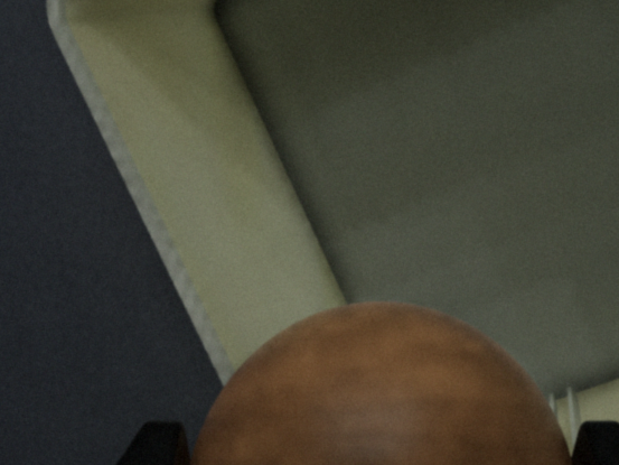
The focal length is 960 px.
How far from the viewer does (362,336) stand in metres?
0.090

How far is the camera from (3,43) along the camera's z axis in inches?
8.74

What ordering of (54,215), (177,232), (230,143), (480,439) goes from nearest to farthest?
(480,439) < (177,232) < (230,143) < (54,215)

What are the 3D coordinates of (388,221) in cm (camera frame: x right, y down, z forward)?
(1.7, -0.2, 20.8)

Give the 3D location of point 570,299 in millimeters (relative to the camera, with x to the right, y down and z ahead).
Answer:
(56, 14, 203)

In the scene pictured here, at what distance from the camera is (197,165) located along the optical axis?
0.554 ft

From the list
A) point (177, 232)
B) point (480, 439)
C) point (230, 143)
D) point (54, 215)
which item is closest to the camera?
point (480, 439)

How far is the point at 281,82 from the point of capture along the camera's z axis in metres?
0.207

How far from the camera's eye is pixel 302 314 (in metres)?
0.188

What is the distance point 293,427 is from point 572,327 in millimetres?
132

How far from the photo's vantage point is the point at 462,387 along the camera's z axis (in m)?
0.087

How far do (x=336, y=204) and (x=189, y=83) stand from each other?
0.046 metres

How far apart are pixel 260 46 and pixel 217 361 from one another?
0.083 meters

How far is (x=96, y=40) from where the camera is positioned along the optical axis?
152 millimetres

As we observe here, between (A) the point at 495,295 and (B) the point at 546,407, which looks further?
(A) the point at 495,295

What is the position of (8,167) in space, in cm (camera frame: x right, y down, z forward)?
(-7.1, -1.5, 22.9)

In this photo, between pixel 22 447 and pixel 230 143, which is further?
pixel 22 447

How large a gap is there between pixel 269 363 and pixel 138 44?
89mm

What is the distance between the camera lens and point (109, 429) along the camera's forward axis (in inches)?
9.36

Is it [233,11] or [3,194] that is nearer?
[233,11]

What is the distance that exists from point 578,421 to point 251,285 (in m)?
0.074

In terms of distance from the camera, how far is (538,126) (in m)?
0.196

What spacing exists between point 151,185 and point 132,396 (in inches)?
3.88
